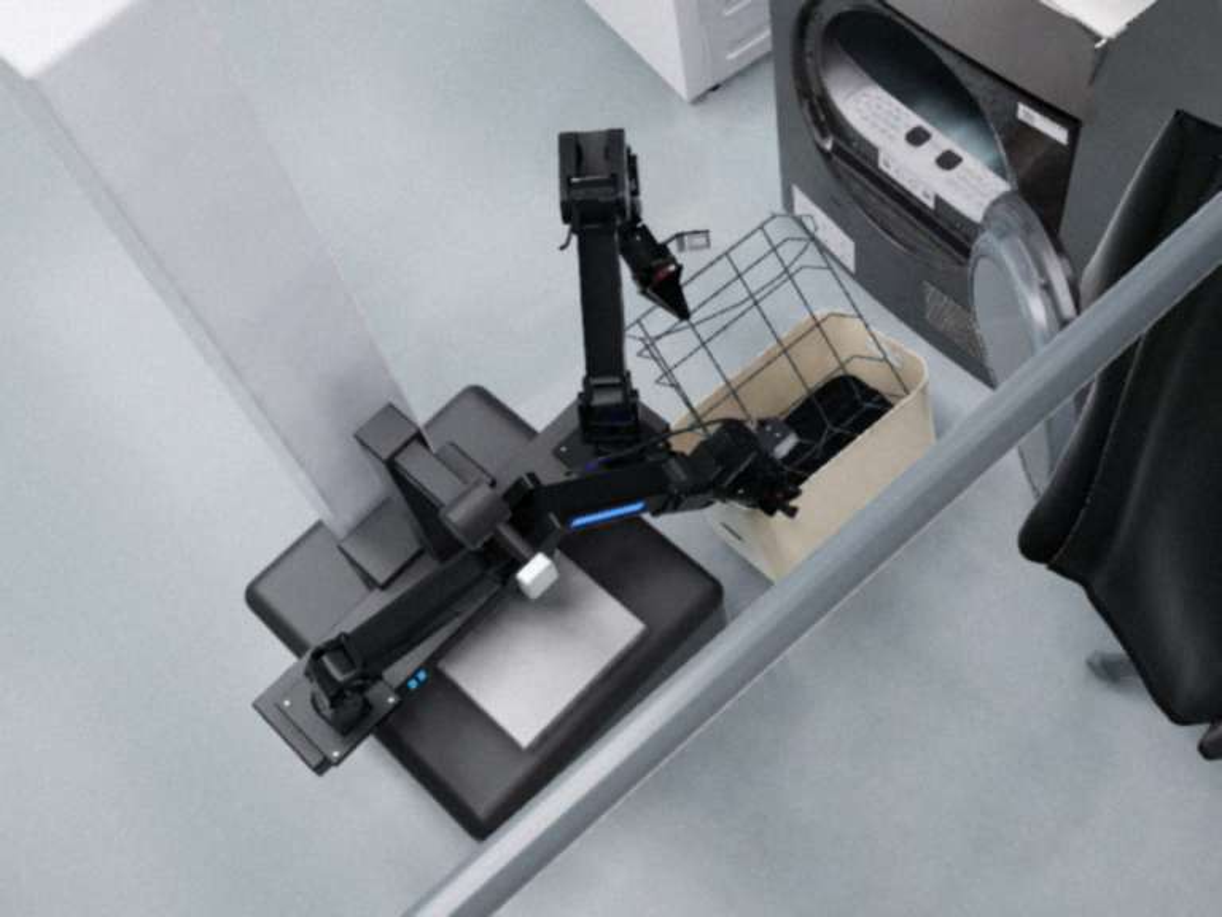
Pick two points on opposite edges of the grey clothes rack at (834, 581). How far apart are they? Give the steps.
Physical size ≈ 2.8 cm
Endpoints: (810, 554), (848, 596)
Apparent size = √((848 − 810)² + (596 − 554)²) = 57 px
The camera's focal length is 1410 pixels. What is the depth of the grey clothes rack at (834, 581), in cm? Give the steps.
Depth = focal length × physical size / apparent size = 1410 × 2.8 / 57 = 69.3 cm
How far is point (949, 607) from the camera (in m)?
2.206
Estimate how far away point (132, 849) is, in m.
2.211
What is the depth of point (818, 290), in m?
2.528
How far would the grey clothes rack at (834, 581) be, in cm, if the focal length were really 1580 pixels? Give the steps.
Depth = focal length × physical size / apparent size = 1580 × 2.8 / 57 = 77.6 cm
